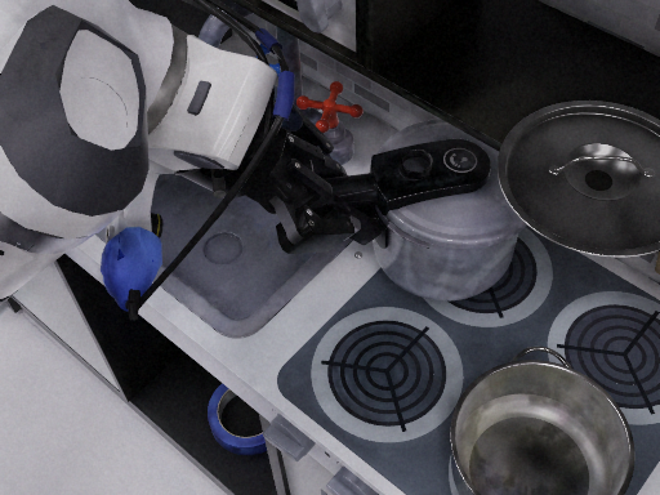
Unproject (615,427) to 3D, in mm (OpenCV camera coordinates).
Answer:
(196, 124, 592)

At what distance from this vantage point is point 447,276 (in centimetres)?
66.2

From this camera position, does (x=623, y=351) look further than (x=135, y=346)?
No

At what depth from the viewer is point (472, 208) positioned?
2.082 ft

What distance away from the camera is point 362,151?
80.8 cm

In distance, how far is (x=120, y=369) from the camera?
1.09 metres

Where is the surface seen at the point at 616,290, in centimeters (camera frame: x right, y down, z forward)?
(23.5, 3.5, 70.7)

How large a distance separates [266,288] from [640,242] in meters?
0.40

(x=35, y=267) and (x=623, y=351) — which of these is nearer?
(x=35, y=267)

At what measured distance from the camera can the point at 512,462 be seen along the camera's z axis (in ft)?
2.04

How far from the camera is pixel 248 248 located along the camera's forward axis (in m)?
0.83

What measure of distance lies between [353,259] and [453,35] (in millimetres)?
224

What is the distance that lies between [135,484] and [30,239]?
818mm

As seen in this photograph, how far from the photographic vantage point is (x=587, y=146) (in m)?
0.51

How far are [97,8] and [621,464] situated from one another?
44.0cm

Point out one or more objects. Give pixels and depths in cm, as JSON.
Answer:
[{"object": "silver metal utensil", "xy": [545, 174], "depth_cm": 50.3}, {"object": "silver metal pot", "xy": [494, 435], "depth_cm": 63.6}]

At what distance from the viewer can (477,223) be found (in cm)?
62.9
